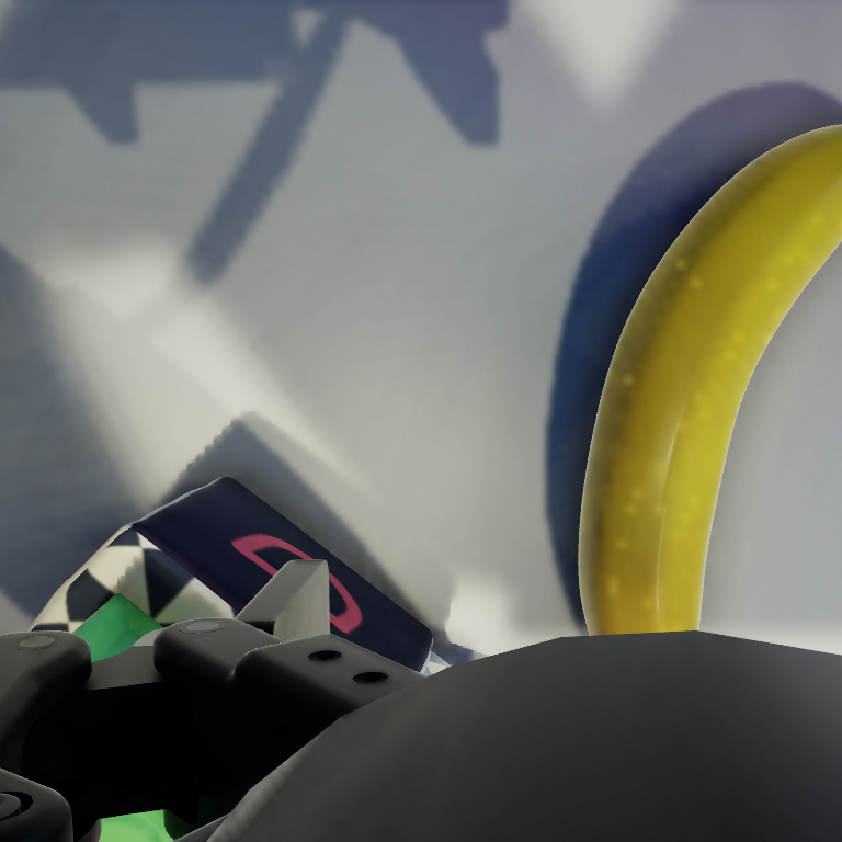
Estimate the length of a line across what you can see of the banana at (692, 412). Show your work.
Actual span ≈ 14.8 cm
Edge pixels: (587, 630), (832, 126)
Span in pixels = √((832 − 587)² + (630 − 126)²) = 560 px
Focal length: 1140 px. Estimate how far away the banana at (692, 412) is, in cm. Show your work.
Depth = focal length × actual span ÷ span in pixels = 1140 × 14.8 ÷ 560 = 30.1 cm
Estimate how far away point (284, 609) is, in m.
0.158
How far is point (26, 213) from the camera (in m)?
0.322
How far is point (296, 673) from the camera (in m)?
0.115
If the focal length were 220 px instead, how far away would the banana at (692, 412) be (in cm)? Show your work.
Depth = focal length × actual span ÷ span in pixels = 220 × 14.8 ÷ 560 = 5.8 cm
